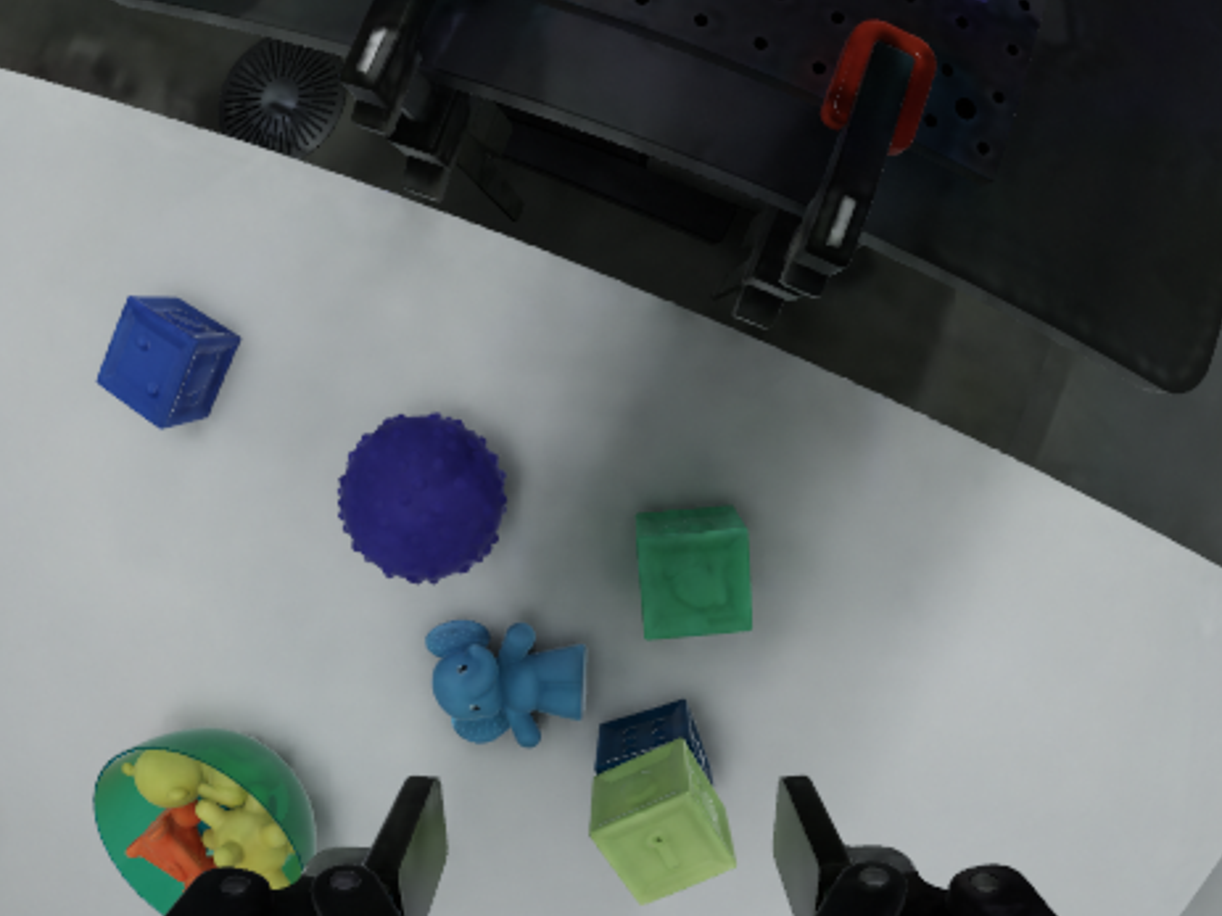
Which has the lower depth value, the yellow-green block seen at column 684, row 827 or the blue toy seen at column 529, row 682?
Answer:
I'd say the yellow-green block.
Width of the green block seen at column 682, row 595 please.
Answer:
Around 5.3 centimeters, I'd say.
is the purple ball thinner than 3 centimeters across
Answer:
no
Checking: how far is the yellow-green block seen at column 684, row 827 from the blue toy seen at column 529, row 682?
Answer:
The distance is about 12.0 centimeters.
